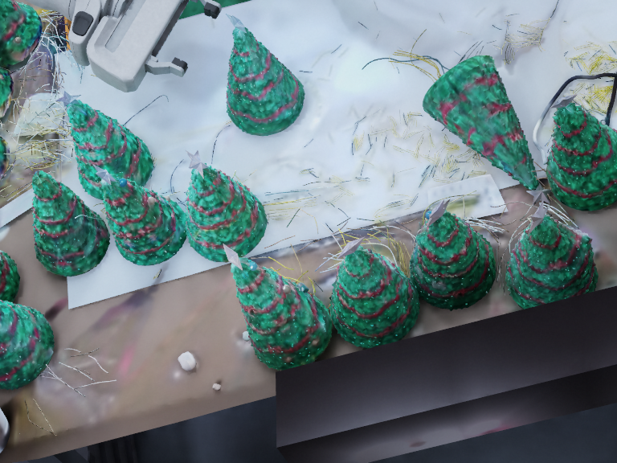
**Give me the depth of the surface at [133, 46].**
180 cm, roughly.

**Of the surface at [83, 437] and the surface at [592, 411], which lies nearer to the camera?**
The surface at [83, 437], it seems.

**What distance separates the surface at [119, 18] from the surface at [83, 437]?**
52 cm or so.

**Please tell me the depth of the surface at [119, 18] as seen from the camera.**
The surface at [119, 18] sits about 181 cm away.

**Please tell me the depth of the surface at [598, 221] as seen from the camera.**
172 cm.

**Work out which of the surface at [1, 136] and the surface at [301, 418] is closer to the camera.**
The surface at [301, 418] is closer to the camera.

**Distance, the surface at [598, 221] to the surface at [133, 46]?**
They're about 61 cm apart.

